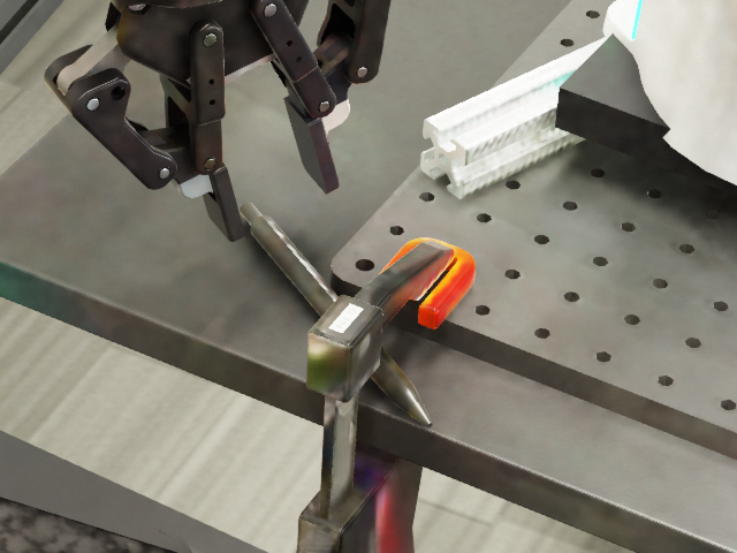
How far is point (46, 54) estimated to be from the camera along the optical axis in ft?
9.32

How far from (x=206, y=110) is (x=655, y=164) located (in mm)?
187

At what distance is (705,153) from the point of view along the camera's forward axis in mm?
1143

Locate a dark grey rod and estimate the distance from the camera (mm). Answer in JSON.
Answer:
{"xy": [279, 248], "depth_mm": 1160}

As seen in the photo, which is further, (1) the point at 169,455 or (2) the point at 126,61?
(1) the point at 169,455

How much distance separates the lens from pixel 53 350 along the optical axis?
250.2 centimetres

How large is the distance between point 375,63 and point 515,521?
1.27 metres

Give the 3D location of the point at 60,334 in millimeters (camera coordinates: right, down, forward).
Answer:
(-259, 49, 2519)

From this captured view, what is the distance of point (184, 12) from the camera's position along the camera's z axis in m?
1.07

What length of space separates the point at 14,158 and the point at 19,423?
362 mm

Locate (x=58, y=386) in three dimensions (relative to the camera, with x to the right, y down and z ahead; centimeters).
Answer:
(-25.6, 9.1, 246.7)

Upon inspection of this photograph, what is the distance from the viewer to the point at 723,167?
1139mm

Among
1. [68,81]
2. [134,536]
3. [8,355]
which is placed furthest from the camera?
[8,355]

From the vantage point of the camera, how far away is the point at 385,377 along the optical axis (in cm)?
110.4

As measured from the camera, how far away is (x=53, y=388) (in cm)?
246.4

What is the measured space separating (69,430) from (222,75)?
4.474 ft

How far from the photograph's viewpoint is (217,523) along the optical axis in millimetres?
2348

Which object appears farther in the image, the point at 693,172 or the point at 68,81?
the point at 693,172
